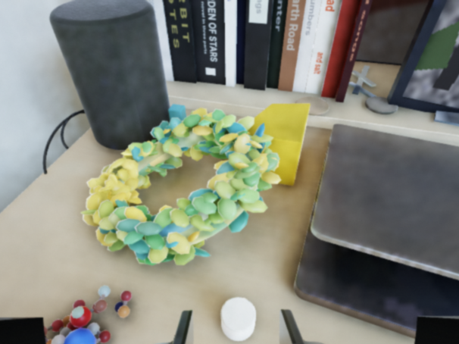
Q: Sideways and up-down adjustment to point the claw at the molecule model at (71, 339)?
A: left by 111 millimetres, down by 25 millimetres
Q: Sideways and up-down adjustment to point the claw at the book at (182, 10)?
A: left by 67 millimetres, up by 299 millimetres
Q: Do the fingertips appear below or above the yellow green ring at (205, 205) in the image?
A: below
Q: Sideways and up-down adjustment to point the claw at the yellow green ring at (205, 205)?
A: left by 22 millimetres, up by 60 millimetres
